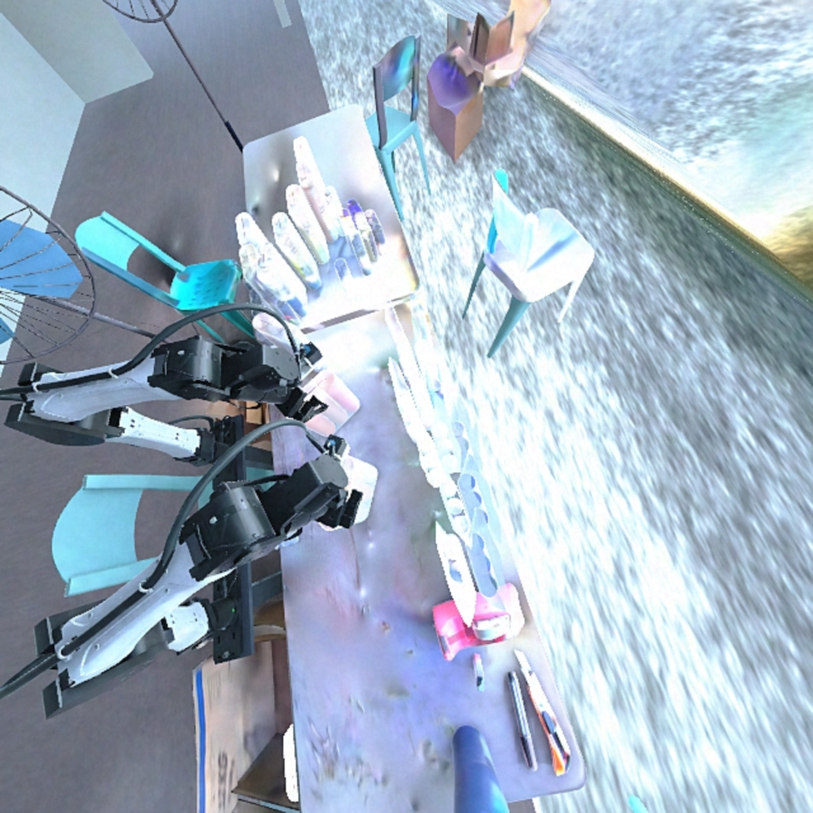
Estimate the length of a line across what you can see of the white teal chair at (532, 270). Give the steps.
Real size ≈ 48.4 cm
Opposite edges: (478, 259), (581, 281)
Size in pixels = sqrt((581 - 478)^2 + (281 - 259)^2) = 105 px
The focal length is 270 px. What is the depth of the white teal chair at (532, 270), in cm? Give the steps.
Depth = focal length * real size / size in pixels = 270 * 48.4 / 105 = 124.5 cm
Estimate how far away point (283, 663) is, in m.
1.00
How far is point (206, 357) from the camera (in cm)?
39.2
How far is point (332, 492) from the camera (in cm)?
35.6
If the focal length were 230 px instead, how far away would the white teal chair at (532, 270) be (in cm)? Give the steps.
Depth = focal length * real size / size in pixels = 230 * 48.4 / 105 = 106.0 cm
